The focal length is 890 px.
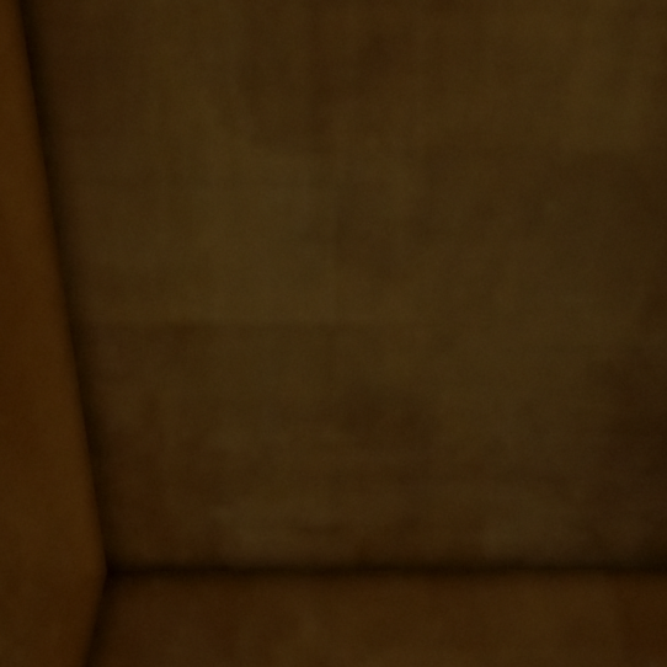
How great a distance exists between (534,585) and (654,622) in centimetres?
4.0

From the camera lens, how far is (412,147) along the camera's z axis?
233mm

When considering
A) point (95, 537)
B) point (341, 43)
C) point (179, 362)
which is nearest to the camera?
point (341, 43)

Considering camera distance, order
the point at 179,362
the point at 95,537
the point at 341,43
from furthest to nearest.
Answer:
the point at 95,537
the point at 179,362
the point at 341,43

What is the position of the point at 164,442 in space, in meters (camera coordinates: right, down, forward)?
(-0.054, 0.035, 0.282)

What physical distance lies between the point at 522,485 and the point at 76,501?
0.144 metres

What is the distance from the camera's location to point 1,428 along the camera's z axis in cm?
19.6

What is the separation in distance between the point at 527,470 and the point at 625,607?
0.203ft

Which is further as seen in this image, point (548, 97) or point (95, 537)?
point (95, 537)

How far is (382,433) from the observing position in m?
0.284

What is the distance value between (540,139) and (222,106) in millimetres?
83

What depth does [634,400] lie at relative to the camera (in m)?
0.281

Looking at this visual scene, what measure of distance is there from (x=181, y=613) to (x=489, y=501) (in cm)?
11.0

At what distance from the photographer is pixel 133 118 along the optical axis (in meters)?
0.225

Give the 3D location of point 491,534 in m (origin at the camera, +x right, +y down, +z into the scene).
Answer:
(0.055, 0.070, 0.310)

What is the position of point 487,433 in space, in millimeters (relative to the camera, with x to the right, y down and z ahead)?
(49, 32, 286)

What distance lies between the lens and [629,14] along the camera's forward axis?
21.7cm

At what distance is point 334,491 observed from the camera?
0.296 metres

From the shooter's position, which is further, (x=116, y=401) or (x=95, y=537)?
(x=95, y=537)

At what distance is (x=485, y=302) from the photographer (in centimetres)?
25.9

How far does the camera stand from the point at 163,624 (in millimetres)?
294

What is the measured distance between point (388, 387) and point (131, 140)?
10.6 cm
